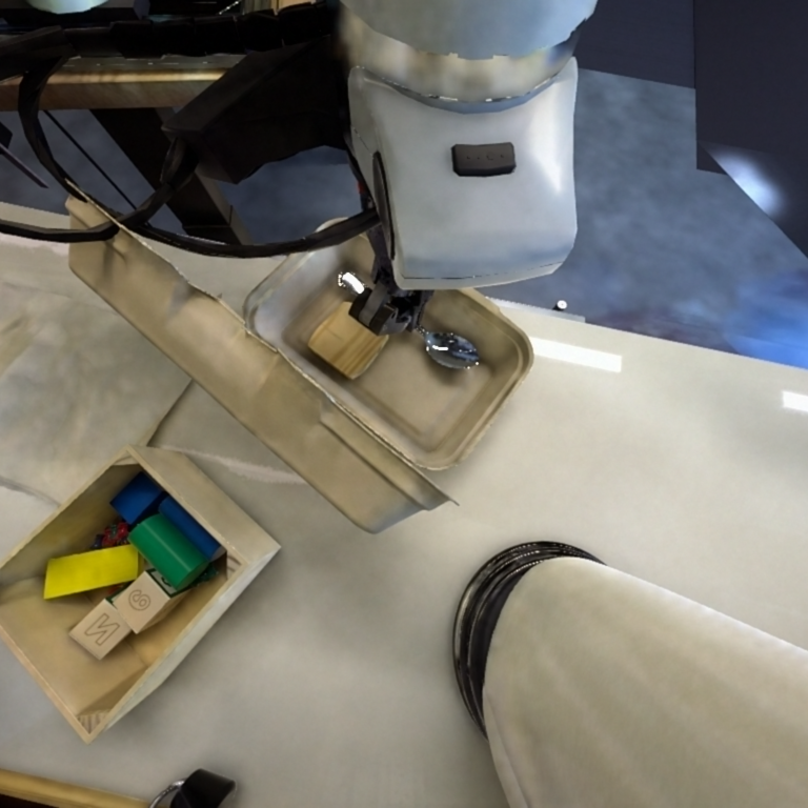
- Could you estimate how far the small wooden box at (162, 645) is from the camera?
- about 0.257 metres
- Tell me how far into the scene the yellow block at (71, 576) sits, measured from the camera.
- about 0.245 metres
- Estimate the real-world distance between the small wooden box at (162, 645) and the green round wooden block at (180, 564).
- about 0.077 metres
